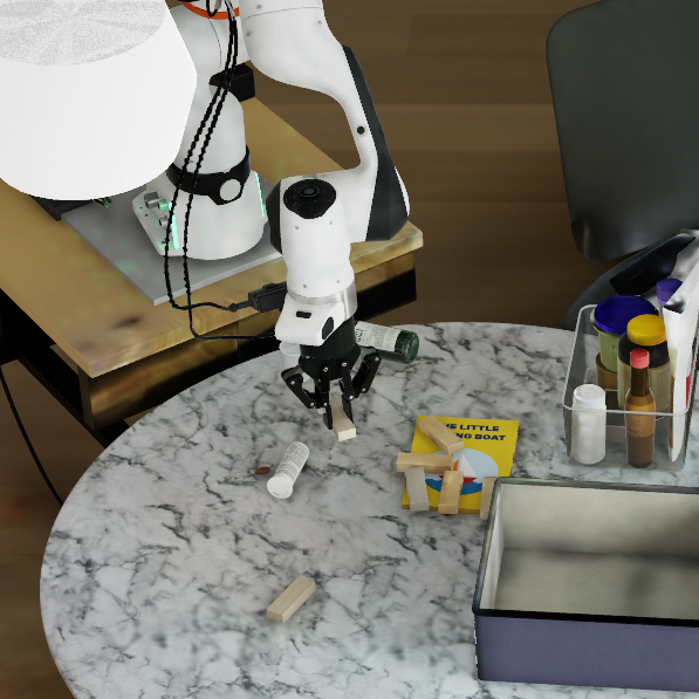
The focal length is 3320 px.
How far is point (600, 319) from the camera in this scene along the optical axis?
4505 mm

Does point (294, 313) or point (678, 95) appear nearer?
point (294, 313)

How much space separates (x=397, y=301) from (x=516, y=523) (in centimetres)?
80.2

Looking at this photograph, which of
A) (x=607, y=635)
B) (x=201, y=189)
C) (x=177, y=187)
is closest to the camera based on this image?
(x=607, y=635)

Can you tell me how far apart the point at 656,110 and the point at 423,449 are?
1.102m

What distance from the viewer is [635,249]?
17.882ft

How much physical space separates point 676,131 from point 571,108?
0.200 meters

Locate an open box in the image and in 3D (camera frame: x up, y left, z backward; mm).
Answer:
(639, 584), at (-300, -370, -4237)

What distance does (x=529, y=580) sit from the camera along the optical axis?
4257 millimetres

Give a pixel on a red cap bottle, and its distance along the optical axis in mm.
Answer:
(638, 381), 4356 mm

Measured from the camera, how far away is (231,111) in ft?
15.649

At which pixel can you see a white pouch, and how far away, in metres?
(683,313), 4.322 metres

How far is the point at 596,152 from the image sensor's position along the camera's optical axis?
17.545 feet

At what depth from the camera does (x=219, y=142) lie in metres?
4.775

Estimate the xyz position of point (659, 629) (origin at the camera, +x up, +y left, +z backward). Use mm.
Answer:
(-338, -375, -4014)

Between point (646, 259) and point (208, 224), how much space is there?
82.8cm

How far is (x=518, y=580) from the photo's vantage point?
425.9 cm

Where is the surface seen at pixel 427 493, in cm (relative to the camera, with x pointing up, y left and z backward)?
(-19.1, -10.4, -440.8)

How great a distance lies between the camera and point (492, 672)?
4.095 metres

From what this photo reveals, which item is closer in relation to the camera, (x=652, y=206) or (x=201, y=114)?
(x=201, y=114)
